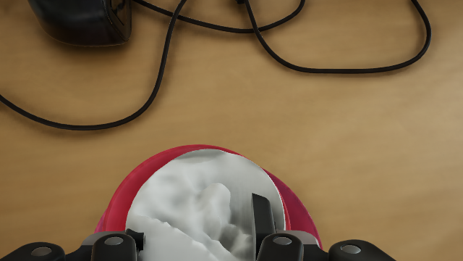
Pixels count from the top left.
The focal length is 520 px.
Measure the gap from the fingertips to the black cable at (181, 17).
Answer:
8 inches in a straight line.
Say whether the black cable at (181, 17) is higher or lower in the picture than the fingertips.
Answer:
The black cable at (181, 17) is higher in the picture.
